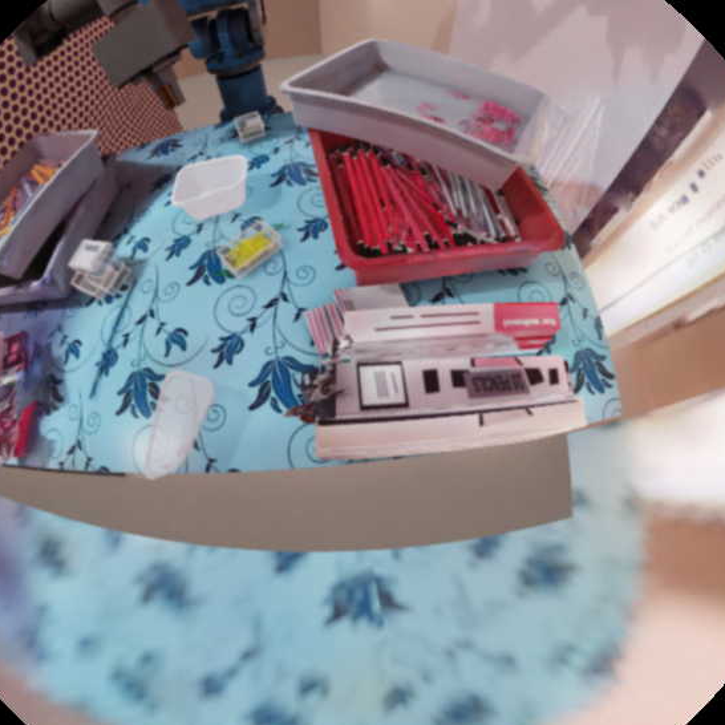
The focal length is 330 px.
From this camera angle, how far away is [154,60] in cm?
23.1

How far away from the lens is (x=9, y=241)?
0.763 ft

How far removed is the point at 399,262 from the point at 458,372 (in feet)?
0.371

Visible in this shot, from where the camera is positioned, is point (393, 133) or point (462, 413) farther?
point (393, 133)

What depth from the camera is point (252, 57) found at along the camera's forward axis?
1.412 feet

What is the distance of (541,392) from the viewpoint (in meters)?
0.247

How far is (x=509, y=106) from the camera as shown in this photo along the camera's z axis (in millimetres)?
375

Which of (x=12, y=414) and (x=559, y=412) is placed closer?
(x=559, y=412)

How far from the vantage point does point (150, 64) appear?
238mm

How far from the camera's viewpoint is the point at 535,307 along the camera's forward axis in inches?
11.68

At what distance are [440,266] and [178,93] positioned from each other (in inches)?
16.69

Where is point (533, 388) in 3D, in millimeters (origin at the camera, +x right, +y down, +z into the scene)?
(140, 20, 248)

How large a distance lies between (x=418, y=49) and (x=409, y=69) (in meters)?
0.043

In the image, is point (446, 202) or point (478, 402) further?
point (446, 202)

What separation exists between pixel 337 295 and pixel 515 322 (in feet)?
0.580

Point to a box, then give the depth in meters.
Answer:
(469, 384), 0.249 meters

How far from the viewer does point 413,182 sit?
380mm

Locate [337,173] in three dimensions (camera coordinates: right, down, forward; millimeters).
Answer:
(-32, -252, 395)

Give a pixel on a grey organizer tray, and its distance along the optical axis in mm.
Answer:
(73, 142), 302 mm
